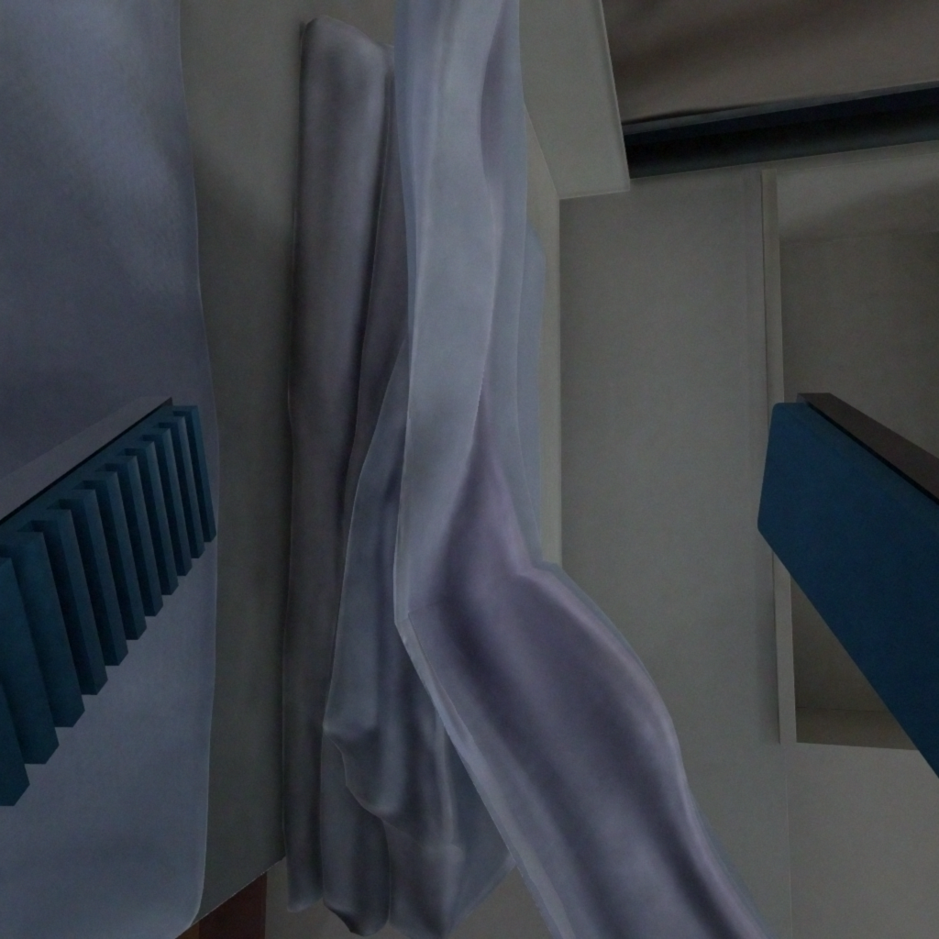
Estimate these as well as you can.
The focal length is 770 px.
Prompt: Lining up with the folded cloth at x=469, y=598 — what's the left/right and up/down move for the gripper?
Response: 2 millimetres left and 30 millimetres down, roughly.

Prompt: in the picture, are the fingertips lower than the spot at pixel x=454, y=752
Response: No.

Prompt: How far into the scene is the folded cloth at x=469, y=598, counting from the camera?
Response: Maybe 120 millimetres.

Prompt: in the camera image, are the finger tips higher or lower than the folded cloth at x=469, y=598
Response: In the camera image, the finger tips appear higher than the folded cloth at x=469, y=598.

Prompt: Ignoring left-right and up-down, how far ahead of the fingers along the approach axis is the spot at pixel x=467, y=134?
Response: 41 millimetres from the fingertips.

